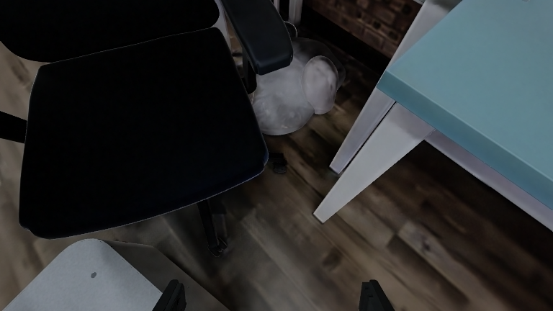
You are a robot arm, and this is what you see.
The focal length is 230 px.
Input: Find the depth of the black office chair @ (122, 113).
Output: 55.6 centimetres
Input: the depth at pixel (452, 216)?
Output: 92.4 centimetres
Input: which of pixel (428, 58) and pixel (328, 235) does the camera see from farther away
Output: pixel (328, 235)
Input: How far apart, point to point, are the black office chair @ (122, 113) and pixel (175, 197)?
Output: 25.4 centimetres
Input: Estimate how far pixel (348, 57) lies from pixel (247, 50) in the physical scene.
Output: 106.0 centimetres
